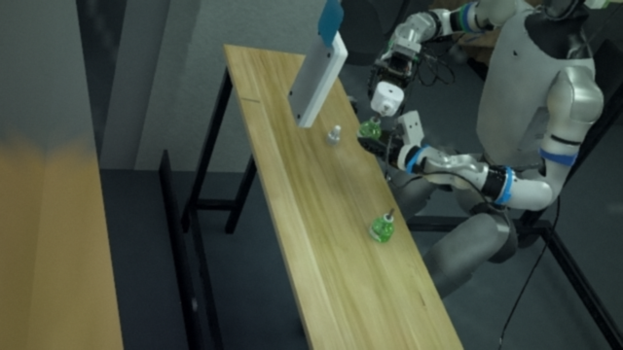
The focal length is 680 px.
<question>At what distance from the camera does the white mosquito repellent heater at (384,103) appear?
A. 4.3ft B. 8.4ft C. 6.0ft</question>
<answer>A.</answer>
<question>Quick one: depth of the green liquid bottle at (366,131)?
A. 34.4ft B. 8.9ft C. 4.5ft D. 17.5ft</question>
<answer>C.</answer>
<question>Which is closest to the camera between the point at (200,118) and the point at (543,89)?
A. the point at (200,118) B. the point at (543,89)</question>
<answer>B.</answer>
